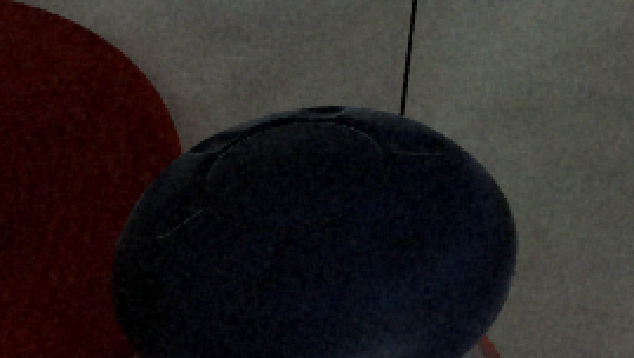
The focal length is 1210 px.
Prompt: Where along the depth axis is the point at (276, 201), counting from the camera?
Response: 0.160m

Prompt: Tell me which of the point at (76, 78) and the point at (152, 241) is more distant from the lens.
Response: The point at (76, 78)

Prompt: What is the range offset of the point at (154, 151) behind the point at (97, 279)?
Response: 0.043m

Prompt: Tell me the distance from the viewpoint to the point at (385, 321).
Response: 0.151m

